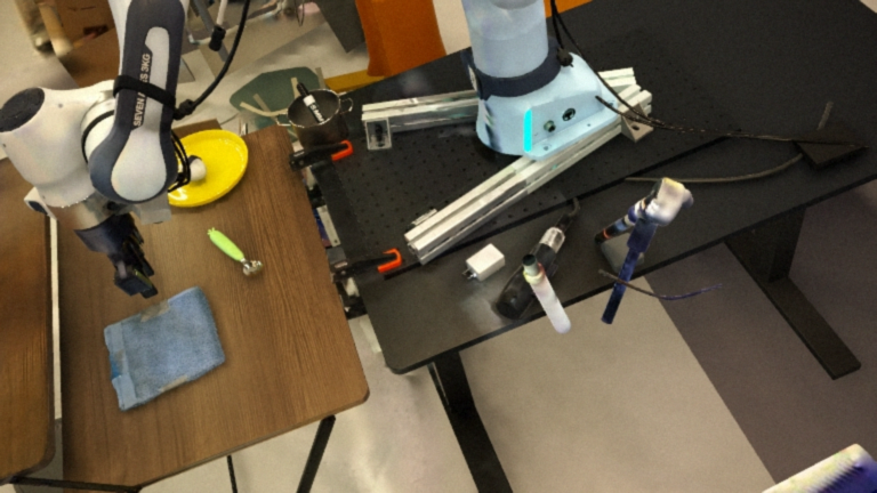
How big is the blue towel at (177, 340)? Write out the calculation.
True size ≈ 17.0 cm
Edge pixels: (110, 372), (214, 323)
Apparent size = √((214 − 110)² + (372 − 323)²) = 115 px
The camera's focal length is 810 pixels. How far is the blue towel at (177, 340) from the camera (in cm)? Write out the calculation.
Distance from the camera = focal length × true size ÷ apparent size = 810 × 17.0 ÷ 115 = 119.7 cm
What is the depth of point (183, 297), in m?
1.303
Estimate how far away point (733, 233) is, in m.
1.173
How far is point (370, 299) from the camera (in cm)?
120.6
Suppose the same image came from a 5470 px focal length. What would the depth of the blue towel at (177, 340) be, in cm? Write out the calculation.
Distance from the camera = focal length × true size ÷ apparent size = 5470 × 17.0 ÷ 115 = 808.6 cm
